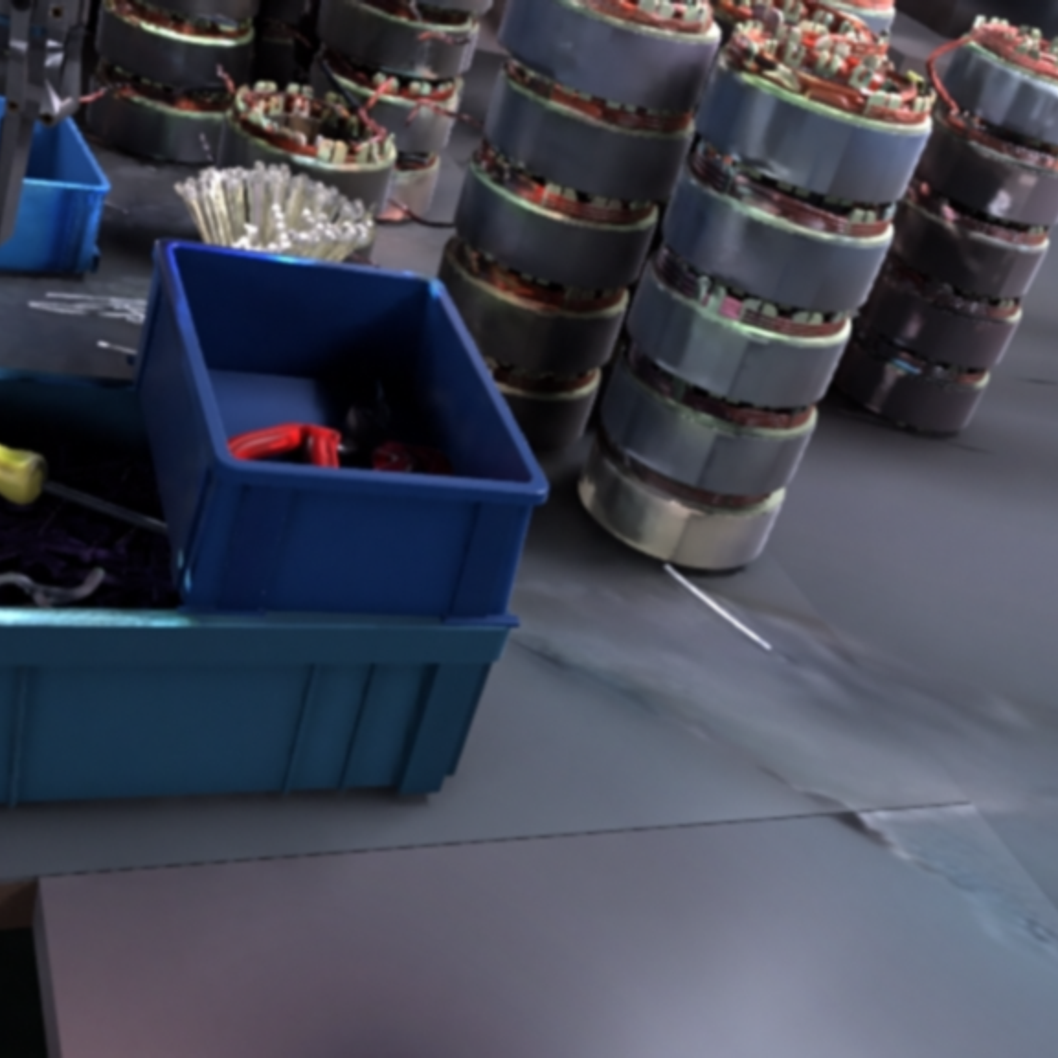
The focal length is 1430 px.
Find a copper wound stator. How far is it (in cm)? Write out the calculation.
Position in the image: (136, 28)
Endpoints: (198, 85), (207, 18)
Span in pixels = √((207 - 198)² + (85 - 18)²) = 68 px
Physical span ≈ 5.1 cm
Depth = focal length × physical span / span in pixels = 1430 × 5.1 / 68 = 107.2 cm
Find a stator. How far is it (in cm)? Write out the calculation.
Position in the image: (882, 114)
Endpoints: (698, 107), (930, 120)
Span in pixels = √((930 - 698)² + (120 - 107)²) = 232 px
Physical span ≈ 12.1 cm
Depth = focal length × physical span / span in pixels = 1430 × 12.1 / 232 = 74.6 cm
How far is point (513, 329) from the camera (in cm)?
85.9
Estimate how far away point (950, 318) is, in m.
1.075
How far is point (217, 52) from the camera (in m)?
1.122
